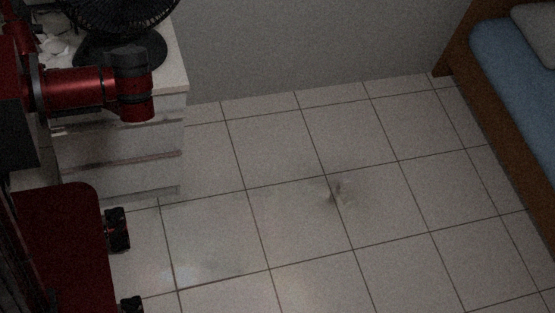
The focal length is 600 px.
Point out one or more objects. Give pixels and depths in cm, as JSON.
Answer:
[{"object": "white desk drawer", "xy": [107, 179], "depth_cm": 234.4}]

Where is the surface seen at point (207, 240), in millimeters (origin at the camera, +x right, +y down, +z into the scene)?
(-296, 354, 2557)

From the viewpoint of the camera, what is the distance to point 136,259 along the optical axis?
246.2 centimetres

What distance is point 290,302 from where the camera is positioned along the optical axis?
2469mm

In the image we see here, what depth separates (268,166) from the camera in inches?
110.42

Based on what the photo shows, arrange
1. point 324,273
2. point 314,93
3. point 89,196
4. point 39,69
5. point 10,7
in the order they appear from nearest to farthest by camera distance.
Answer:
1. point 39,69
2. point 10,7
3. point 89,196
4. point 324,273
5. point 314,93

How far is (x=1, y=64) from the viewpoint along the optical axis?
1.29 meters

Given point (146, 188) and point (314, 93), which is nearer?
point (146, 188)

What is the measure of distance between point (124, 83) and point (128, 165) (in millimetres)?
948

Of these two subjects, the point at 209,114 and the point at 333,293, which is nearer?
the point at 333,293

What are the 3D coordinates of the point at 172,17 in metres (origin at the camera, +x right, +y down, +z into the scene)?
(-0.416, -0.549, 2.399)

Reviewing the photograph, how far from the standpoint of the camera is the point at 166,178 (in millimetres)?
2471

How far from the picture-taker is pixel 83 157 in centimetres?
217.4

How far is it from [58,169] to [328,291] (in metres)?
1.27

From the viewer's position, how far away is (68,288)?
2.03 m

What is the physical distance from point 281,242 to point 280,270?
0.13m

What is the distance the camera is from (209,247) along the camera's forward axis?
2.54 meters

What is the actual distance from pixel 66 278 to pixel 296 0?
4.606ft
